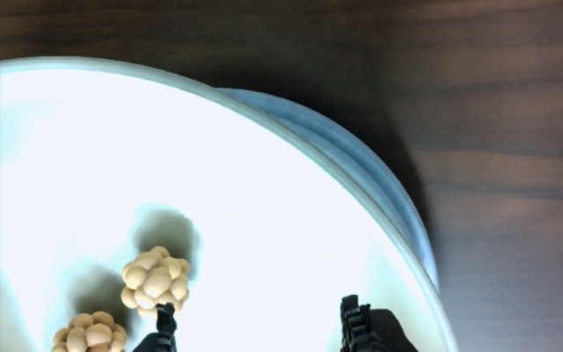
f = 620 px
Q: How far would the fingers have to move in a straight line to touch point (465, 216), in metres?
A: ~0.147 m
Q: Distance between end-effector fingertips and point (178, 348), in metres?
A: ~0.118 m
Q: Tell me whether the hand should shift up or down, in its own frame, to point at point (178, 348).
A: down
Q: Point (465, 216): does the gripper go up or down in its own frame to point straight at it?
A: down
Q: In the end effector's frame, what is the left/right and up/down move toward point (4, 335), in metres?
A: 0.088 m left, 0.076 m down
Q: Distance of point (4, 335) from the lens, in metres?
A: ~0.208 m
